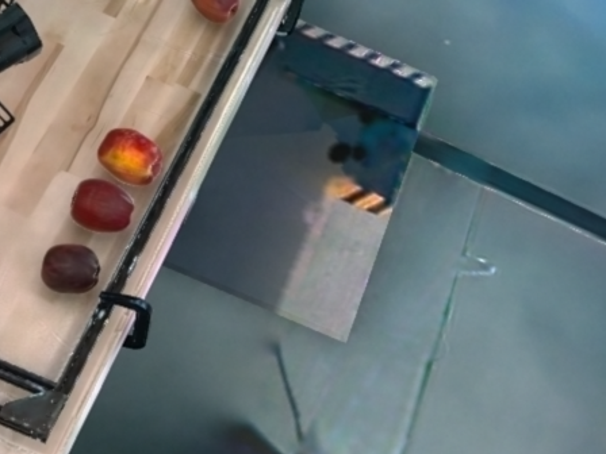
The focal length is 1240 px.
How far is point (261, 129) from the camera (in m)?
3.004
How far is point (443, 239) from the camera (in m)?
2.966
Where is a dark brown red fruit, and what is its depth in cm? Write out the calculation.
Position in the image: (62, 274)
Endpoints: (40, 268), (101, 268)
Size in the image = 101 - 40 = 61 px
Actual size ≈ 8.0 cm
Depth = focal length · actual size / size in the image = 1240 · 8.0 / 61 = 162.6 cm
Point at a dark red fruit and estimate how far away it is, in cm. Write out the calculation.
Position in the image: (110, 204)
Endpoints: (71, 197), (131, 215)
Size in the image = √((131 - 71)² + (215 - 197)²) = 63 px
Actual size ≈ 8.5 cm
Depth = focal length · actual size / size in the image = 1240 · 8.5 / 63 = 167.3 cm
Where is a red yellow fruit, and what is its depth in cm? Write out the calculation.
Position in the image: (144, 160)
Endpoints: (104, 137), (156, 176)
Size in the image = √((156 - 104)² + (176 - 137)²) = 65 px
Actual size ≈ 9.1 cm
Depth = focal length · actual size / size in the image = 1240 · 9.1 / 65 = 173.6 cm
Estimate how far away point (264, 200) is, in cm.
288.4
